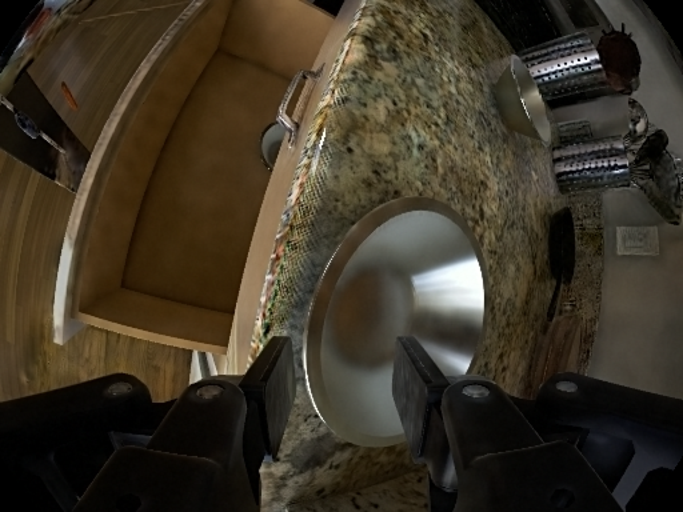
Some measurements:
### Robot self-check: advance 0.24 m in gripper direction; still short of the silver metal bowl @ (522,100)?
No.

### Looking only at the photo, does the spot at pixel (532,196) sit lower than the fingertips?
No.

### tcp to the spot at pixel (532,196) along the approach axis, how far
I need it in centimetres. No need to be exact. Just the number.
27

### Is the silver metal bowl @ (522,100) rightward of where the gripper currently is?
Yes.

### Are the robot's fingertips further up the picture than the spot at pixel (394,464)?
Yes.

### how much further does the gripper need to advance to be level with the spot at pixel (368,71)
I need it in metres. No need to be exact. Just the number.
0.09

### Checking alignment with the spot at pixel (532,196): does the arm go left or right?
right

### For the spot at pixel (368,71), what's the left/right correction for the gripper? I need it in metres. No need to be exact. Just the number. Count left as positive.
-0.02

